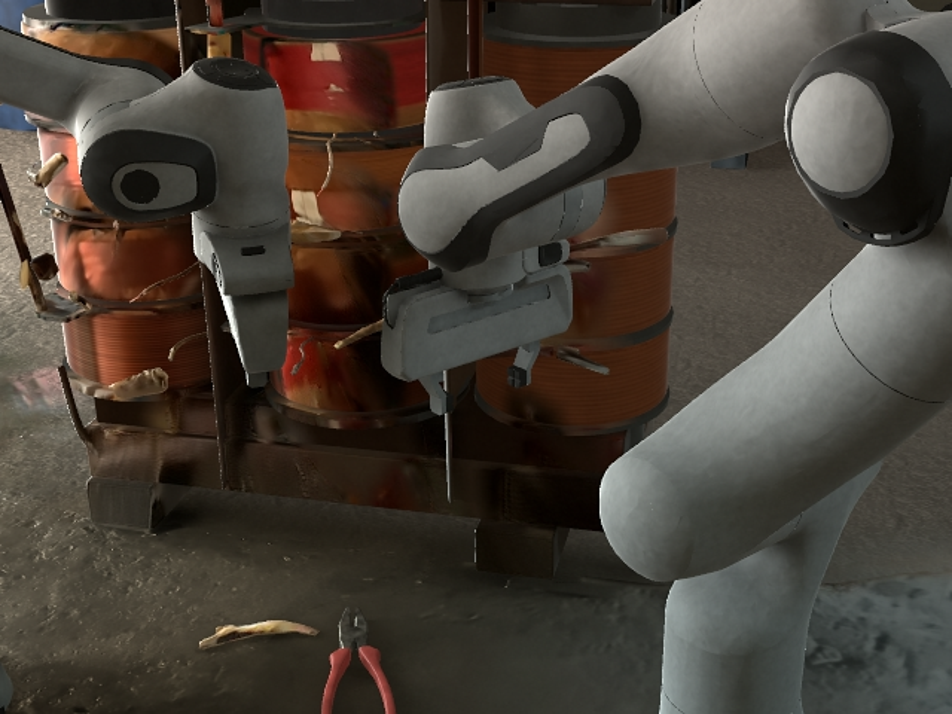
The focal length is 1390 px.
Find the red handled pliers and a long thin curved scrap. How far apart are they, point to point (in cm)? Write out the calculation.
Red handled pliers: at (357, 632), depth: about 144.4 cm
Long thin curved scrap: at (231, 632), depth: about 145.5 cm
Offset in the image plane: about 13.3 cm
Depth offset = 145.5 - 144.4 = 1.1 cm
Straight-line distance = sqrt(offset in the image plane^2 + depth offset^2) = sqrt(13.3^2 + 1.1^2) = 13.3 cm
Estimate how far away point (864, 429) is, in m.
0.896
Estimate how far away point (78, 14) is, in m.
1.493
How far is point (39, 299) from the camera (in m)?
1.580
